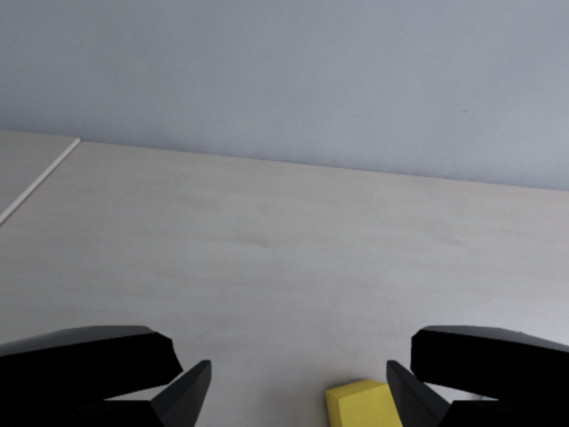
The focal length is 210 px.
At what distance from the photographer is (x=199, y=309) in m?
0.311

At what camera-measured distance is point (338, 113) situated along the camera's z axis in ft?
1.244

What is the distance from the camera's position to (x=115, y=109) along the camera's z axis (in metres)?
0.420

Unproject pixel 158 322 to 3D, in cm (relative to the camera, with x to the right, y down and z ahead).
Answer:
(-16.7, 14.9, 30.0)

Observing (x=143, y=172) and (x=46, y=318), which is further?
(x=143, y=172)

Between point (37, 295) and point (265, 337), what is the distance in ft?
1.037

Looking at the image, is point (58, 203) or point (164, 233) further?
point (58, 203)

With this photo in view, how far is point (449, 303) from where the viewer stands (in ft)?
1.053

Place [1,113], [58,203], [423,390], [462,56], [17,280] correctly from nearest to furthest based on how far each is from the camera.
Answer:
[423,390] → [462,56] → [17,280] → [58,203] → [1,113]

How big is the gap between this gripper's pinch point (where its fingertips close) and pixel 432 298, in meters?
0.334

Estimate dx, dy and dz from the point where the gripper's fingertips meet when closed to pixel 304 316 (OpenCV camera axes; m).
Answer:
(0.026, 0.075, 0.204)

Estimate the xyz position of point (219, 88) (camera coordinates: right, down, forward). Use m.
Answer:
(-0.105, -0.213, 0.366)

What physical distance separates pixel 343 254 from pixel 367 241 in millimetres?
58

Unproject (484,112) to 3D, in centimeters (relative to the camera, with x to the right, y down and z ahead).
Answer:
(36.7, -18.4, 34.7)

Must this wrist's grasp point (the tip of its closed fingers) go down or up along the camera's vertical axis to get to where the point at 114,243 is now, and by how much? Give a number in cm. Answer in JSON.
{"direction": "up", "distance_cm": 2.9}

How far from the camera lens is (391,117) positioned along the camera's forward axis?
1.229ft

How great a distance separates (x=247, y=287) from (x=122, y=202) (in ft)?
0.926

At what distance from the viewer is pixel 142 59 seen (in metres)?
0.343

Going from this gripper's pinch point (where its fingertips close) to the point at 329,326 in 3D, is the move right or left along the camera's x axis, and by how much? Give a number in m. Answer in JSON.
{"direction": "right", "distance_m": 0.061}

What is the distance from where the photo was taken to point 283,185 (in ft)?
1.470

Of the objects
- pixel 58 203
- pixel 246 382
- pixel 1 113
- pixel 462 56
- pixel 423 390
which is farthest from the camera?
pixel 1 113

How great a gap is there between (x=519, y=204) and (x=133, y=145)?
89.9 centimetres

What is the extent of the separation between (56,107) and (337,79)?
51.9 centimetres

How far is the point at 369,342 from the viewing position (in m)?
0.290

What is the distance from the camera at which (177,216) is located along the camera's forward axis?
0.395 meters

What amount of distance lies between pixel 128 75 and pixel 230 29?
0.192m

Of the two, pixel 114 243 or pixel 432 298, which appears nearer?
pixel 432 298
